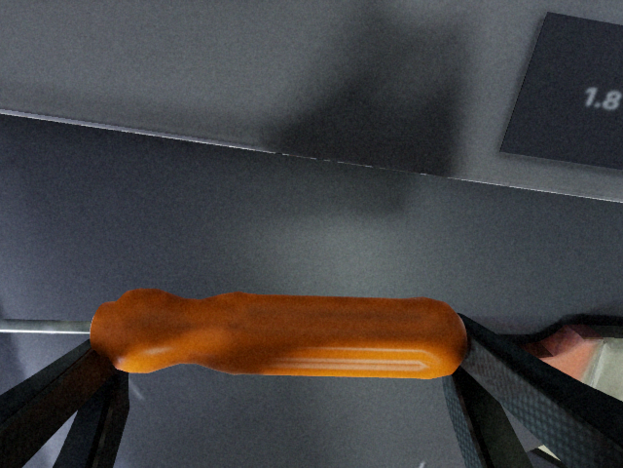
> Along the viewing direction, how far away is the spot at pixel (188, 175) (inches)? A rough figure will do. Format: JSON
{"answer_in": 5}
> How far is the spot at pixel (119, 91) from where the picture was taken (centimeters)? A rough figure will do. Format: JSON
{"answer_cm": 10}
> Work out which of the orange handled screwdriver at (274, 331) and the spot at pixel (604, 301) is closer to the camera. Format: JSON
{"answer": "orange handled screwdriver at (274, 331)"}
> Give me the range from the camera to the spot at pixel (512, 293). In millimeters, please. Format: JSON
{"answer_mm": 165}
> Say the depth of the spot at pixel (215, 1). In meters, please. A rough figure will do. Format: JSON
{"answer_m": 0.09}
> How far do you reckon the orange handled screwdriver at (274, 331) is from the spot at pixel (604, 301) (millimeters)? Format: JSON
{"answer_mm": 166}
